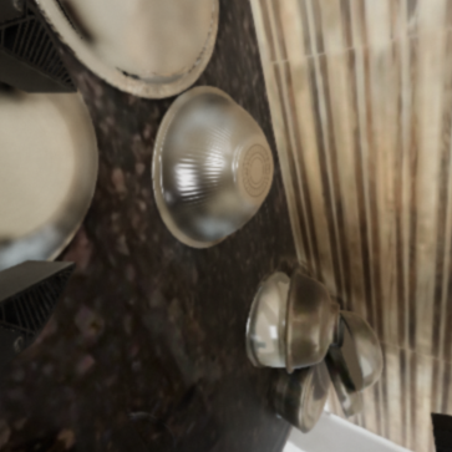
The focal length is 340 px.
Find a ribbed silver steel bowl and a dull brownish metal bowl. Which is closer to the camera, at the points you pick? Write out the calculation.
Ribbed silver steel bowl: pixel (196, 145), depth ≈ 32.1 cm
Dull brownish metal bowl: pixel (313, 328), depth ≈ 47.0 cm
Depths: 32.1 < 47.0
Closer: ribbed silver steel bowl
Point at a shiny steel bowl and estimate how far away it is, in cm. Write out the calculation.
Pixel: (270, 315)
Edges: (264, 367), (269, 275)
Size in the image = √((269 − 264)² + (367 − 275)²) = 92 px
True size ≈ 13.7 cm
Distance from the camera = focal length × true size ÷ size in the image = 340 × 13.7 ÷ 92 = 50.6 cm
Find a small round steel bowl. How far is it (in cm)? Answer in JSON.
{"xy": [365, 369], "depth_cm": 47.9}
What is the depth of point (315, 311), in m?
0.48
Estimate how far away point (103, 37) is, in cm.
25.9
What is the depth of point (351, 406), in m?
0.53
